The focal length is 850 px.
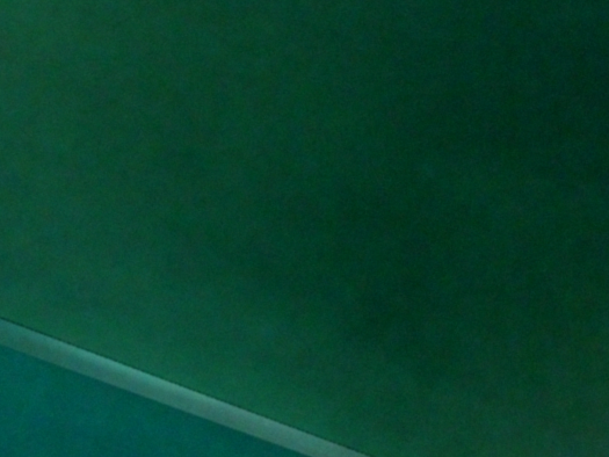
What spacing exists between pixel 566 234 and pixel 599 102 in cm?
2.9

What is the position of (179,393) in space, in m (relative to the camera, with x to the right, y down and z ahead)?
(-0.027, 0.036, 0.181)

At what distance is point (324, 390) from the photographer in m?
0.189

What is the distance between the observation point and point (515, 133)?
0.541ft

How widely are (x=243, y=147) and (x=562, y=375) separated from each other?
0.097 m

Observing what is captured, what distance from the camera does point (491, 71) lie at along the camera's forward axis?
15.7 cm

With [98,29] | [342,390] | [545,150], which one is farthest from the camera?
[342,390]

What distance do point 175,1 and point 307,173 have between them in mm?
40

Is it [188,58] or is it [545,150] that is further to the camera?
[545,150]

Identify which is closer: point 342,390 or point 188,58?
point 188,58

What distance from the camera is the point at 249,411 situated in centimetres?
18.8

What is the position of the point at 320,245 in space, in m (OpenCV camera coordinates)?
(0.003, 0.003, 0.169)

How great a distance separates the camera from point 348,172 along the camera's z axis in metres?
0.162

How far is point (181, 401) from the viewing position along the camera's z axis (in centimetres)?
18.3

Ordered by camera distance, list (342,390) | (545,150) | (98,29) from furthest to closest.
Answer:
1. (342,390)
2. (545,150)
3. (98,29)

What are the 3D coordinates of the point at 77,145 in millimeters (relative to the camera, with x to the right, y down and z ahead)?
(-40, -15, 148)

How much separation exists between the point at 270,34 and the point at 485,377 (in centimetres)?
9.6

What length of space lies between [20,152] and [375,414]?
100 mm

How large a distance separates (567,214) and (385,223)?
0.038 m

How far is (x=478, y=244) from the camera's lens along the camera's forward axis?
0.176 meters

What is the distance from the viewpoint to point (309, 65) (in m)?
0.150

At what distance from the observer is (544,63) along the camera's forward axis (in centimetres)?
15.8
